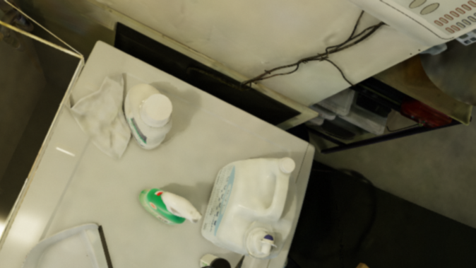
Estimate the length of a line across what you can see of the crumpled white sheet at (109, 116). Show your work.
Real size ≈ 15.3 cm
Opposite edges: (95, 92), (127, 146)
Apparent size = √((127 − 95)² + (146 − 92)²) = 63 px
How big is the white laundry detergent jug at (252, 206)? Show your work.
Real size ≈ 21.9 cm
Opposite edges: (238, 253), (267, 158)
Apparent size = √((267 − 238)² + (253 − 158)²) = 99 px
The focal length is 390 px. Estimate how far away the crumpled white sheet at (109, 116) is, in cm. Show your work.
Distance = focal length × real size / apparent size = 390 × 15.3 / 63 = 94.7 cm
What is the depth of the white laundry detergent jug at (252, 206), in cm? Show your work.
Distance = focal length × real size / apparent size = 390 × 21.9 / 99 = 86.3 cm
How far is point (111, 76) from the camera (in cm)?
96.4
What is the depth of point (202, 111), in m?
1.054
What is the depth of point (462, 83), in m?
1.218
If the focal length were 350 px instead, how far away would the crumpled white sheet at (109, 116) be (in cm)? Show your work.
Distance = focal length × real size / apparent size = 350 × 15.3 / 63 = 85.0 cm
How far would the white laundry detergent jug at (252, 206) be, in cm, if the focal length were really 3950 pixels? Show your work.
Distance = focal length × real size / apparent size = 3950 × 21.9 / 99 = 873.8 cm
